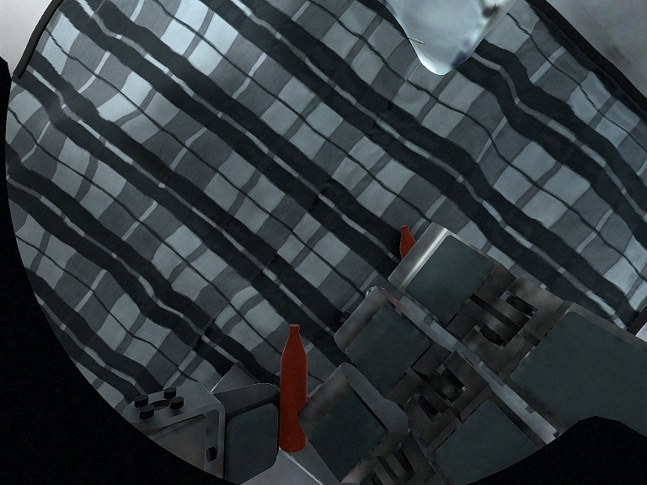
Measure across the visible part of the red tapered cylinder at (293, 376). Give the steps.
True span ≈ 4.7 cm
Edge pixels: (293, 324), (293, 452)
Span in pixels = 452 - 324 = 128 px
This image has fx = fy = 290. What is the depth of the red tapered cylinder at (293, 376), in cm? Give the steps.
Distance from the camera = focal length * true span / span in pixels = 290 * 4.7 / 128 = 10.6 cm
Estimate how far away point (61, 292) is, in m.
0.194
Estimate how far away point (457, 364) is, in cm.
8.9
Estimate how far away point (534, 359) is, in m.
0.069
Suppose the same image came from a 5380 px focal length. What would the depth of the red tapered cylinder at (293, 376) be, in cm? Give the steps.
Distance from the camera = focal length * true span / span in pixels = 5380 * 4.7 / 128 = 197.5 cm
